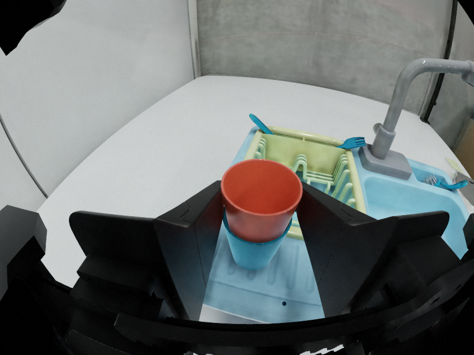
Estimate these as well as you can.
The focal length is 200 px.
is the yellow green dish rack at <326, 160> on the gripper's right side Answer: Yes
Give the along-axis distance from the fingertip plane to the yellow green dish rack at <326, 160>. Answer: 15.9 cm
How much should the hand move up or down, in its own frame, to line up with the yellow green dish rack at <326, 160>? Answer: Down 4.0 cm
